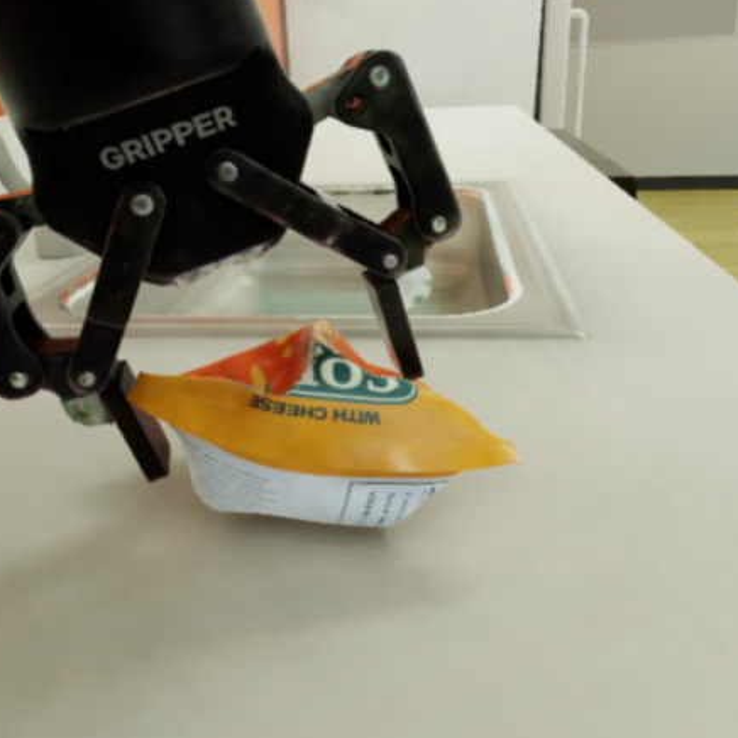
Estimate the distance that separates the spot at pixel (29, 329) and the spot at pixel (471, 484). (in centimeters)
16.1 centimeters.
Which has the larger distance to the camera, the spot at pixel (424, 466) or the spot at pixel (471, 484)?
The spot at pixel (471, 484).
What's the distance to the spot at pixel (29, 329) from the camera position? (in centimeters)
22.4 centimeters.
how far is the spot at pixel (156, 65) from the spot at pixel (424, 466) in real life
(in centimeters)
12.9 centimeters.
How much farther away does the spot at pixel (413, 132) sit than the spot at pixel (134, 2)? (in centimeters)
4.9 centimeters.
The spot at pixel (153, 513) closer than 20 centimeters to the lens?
No.
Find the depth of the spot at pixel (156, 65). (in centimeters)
16.1 centimeters.
